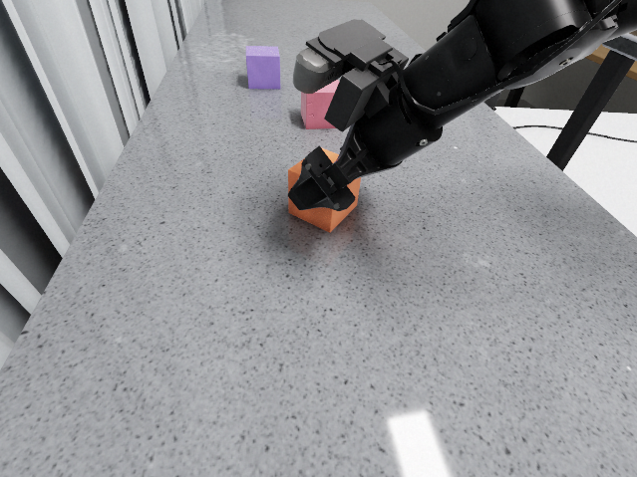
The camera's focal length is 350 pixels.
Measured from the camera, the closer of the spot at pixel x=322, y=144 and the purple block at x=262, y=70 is the spot at pixel x=322, y=144.
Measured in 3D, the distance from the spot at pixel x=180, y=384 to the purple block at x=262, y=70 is 0.578 m.
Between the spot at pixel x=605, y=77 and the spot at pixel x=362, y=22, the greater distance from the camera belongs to the spot at pixel x=605, y=77.
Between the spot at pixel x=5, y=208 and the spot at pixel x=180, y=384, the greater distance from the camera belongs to the spot at pixel x=5, y=208.
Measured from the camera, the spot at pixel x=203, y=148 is 0.512 m away.
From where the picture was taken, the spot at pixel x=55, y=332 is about 0.296 m away.
